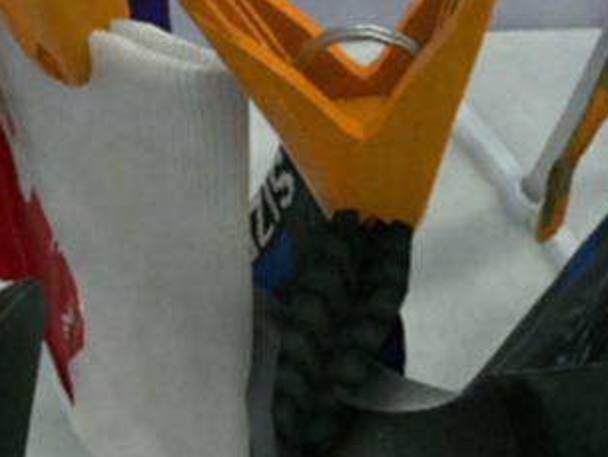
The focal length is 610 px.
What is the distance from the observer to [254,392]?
0.133m

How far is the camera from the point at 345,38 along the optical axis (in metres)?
0.073

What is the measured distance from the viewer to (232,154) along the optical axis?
95 millimetres

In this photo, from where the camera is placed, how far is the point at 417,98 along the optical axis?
0.232ft

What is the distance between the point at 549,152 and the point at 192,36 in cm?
38.0

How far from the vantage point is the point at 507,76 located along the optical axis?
0.747m

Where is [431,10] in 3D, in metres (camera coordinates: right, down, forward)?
(0.017, -0.028, 0.075)

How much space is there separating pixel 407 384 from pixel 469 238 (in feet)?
1.580

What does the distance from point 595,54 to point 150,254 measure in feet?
1.454

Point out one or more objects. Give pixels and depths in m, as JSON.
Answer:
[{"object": "striped sock", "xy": [591, 114], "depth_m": 0.286}, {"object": "white sock", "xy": [146, 110], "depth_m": 0.095}]

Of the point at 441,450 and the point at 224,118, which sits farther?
the point at 224,118

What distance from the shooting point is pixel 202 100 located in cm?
8.9

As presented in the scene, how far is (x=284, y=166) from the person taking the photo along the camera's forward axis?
0.465 feet

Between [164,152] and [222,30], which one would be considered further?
[164,152]

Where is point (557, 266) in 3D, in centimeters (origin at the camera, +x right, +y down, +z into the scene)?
(24.2, 3.3, 54.5)

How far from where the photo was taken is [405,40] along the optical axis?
0.074 meters

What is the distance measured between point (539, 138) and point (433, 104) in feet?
2.181

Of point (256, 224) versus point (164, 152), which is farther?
point (256, 224)
